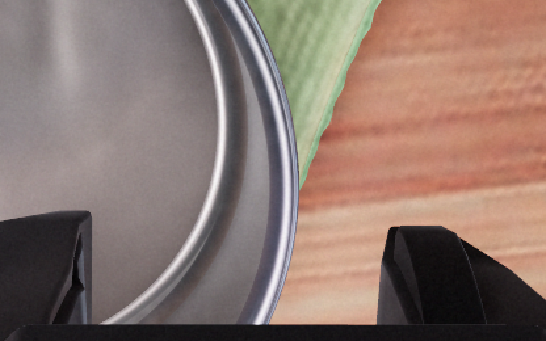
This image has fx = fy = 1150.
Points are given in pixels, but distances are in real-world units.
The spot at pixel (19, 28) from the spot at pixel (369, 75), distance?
Roughly 5.3 centimetres.

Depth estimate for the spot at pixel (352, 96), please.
Roughly 17.8 centimetres.

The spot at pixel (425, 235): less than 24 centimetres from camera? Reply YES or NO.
YES.

